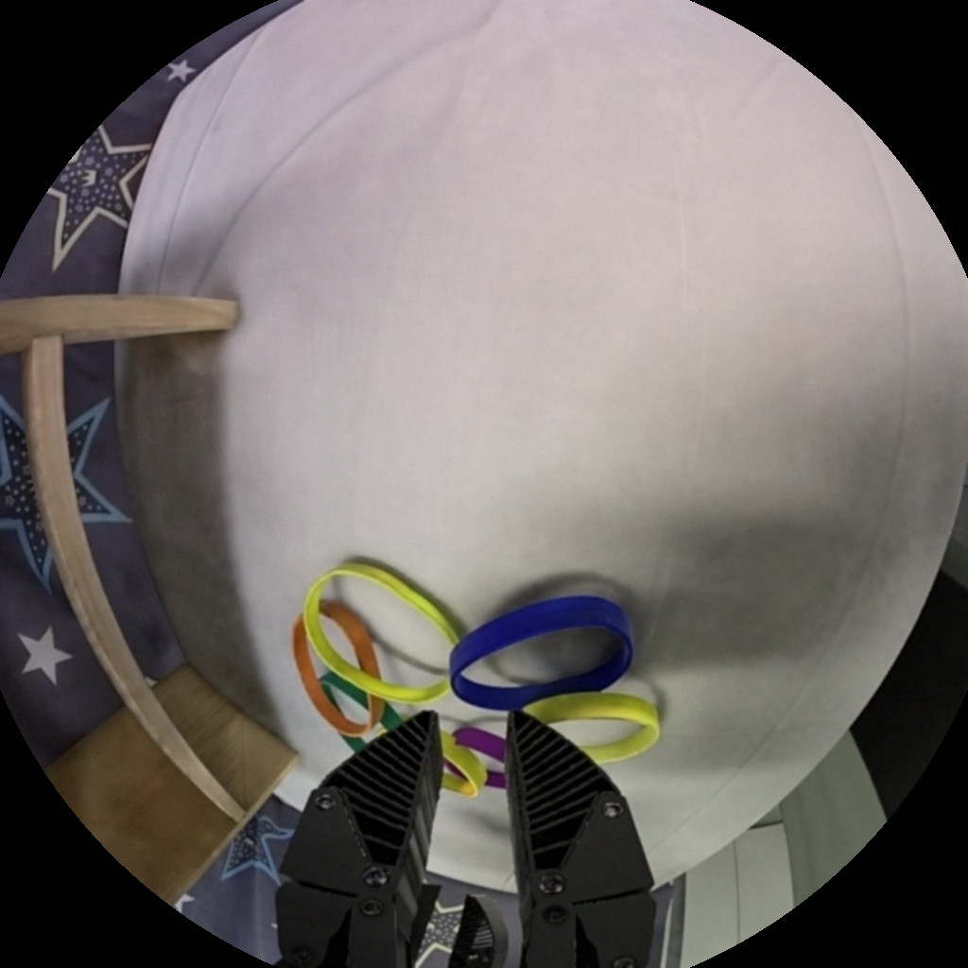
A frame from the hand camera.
[request] For a straight-on approach to the wooden peg rack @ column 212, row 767, what lateral and vertical repositioning does the gripper need first, in m? Digits only. Positive means right and up.
[reply] [-0.260, -0.192]
[request] Determine if point column 431, row 215 is positioned left of the end effector. (yes/no)
[reply] Yes.
[request] How far does the hand have to reach forward to get level with point column 654, row 791, in m? Digits only.
[reply] 0.041
[request] Would moving the gripper 0.1 metres in its pointing direction leave it still before the orange wristband @ column 301, row 636? (yes/no)
[reply] No.
[request] Along the approach axis, how far is the yellow wristband @ column 637, row 741 ahead of the jaws, in m? Digits only.
[reply] 0.028
[request] Tell me the sideways distance I'd have to cover to line up with the blue wristband @ column 619, row 621. Answer in m. Digits only. Positive means right.
[reply] 0.049
